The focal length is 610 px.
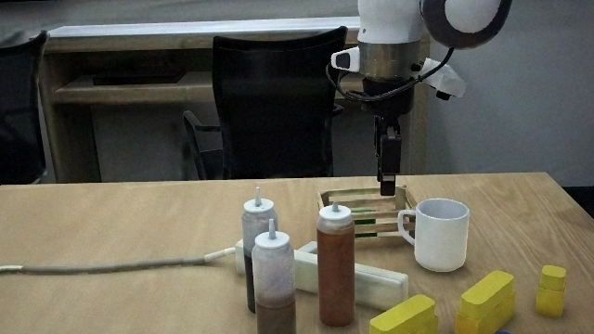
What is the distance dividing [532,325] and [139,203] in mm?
750

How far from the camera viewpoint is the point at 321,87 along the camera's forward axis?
1.981 metres

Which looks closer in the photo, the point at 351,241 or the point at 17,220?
the point at 351,241

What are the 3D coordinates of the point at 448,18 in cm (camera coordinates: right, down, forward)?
(18.0, -17.7, 72.2)

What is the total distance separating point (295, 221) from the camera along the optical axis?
3.588 feet

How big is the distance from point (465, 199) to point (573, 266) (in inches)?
11.04

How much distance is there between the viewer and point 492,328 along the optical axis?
75.4 cm

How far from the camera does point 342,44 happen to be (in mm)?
1897

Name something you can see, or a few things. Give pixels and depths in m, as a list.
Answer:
- reddish-brown sauce bottle (342, 295): 0.768 m
- white mug (434, 237): 0.882 m
- small yellow toy brick (548, 282): 0.780 m

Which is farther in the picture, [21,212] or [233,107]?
[233,107]

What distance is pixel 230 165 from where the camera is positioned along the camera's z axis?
1.983 meters

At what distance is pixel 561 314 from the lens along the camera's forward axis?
0.790 metres

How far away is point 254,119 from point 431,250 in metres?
1.127

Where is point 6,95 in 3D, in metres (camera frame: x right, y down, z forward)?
(-0.979, -0.242, 2.048)

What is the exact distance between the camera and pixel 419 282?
0.883m

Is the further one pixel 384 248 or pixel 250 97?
pixel 250 97

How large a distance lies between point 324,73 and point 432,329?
132.3 cm

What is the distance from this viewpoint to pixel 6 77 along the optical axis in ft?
6.623
